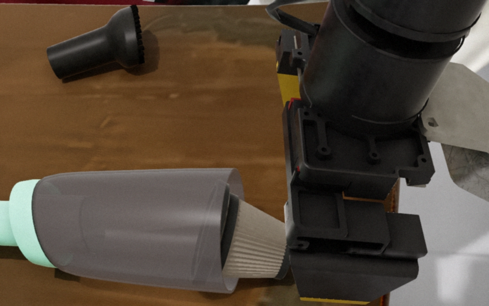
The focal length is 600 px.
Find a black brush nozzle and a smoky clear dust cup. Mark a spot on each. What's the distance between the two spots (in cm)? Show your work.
Black brush nozzle: pixel (118, 32), depth ≈ 54.9 cm
Smoky clear dust cup: pixel (85, 212), depth ≈ 37.7 cm
Difference across the image ≈ 14.7 cm
Depth difference = 54.9 - 37.7 = 17.2 cm
Straight-line distance = √(difference across the image² + depth difference²) = √(14.7² + 17.2²) = 22.6 cm
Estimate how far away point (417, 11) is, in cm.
21.8
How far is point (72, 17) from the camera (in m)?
0.649
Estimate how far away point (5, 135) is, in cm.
53.6
